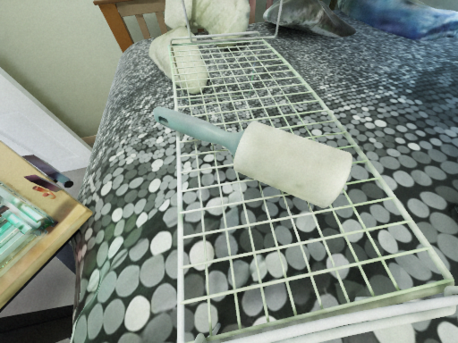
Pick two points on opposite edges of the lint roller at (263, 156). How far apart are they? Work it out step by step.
Real span ≈ 23.1 cm
Edges: (155, 120), (345, 183)
Span in pixels = √((345 − 155)² + (183 − 120)²) = 200 px
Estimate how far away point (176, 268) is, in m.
0.285
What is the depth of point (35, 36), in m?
0.927
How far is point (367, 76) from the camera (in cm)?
59.8
